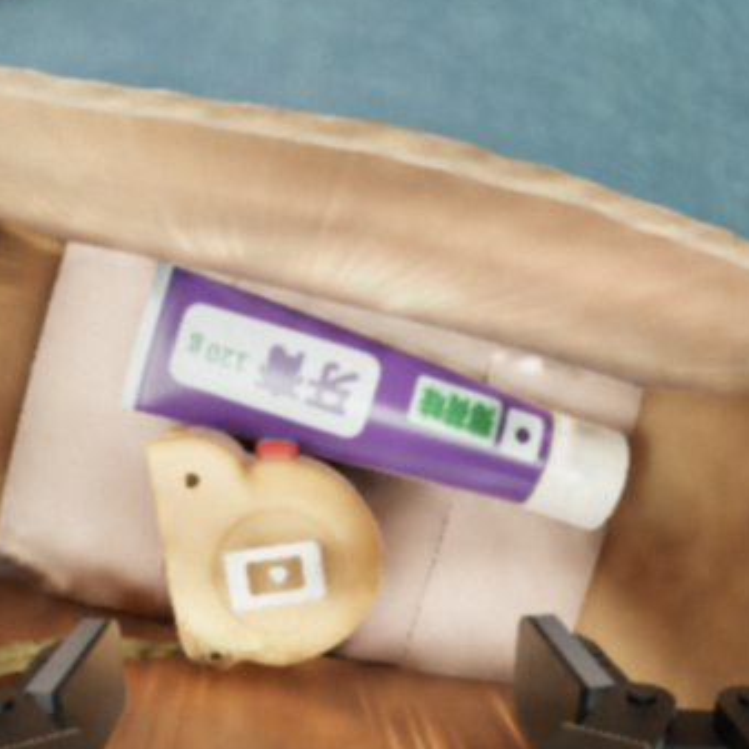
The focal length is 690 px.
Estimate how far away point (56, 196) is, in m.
0.128
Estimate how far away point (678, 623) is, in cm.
18.1
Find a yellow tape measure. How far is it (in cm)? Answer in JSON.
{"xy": [258, 538], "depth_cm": 19.9}
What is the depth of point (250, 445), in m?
0.231
